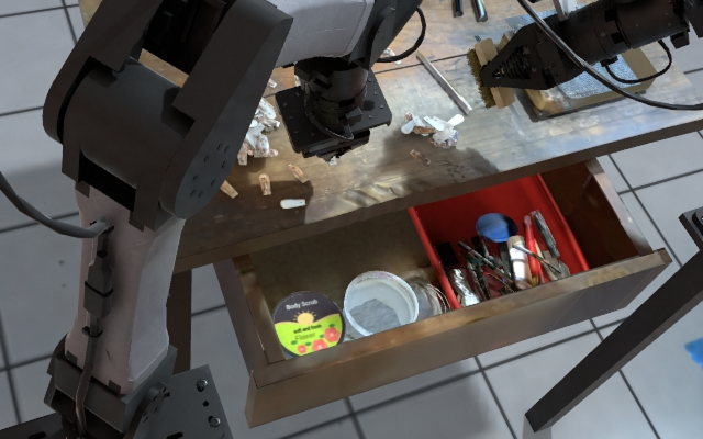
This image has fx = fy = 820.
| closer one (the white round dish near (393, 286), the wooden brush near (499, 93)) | The wooden brush |
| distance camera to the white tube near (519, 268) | 1089 millimeters |
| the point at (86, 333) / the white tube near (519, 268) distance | 669 millimeters |
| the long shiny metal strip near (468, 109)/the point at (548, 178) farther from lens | The point at (548, 178) |
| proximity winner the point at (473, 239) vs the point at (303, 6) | The point at (303, 6) |
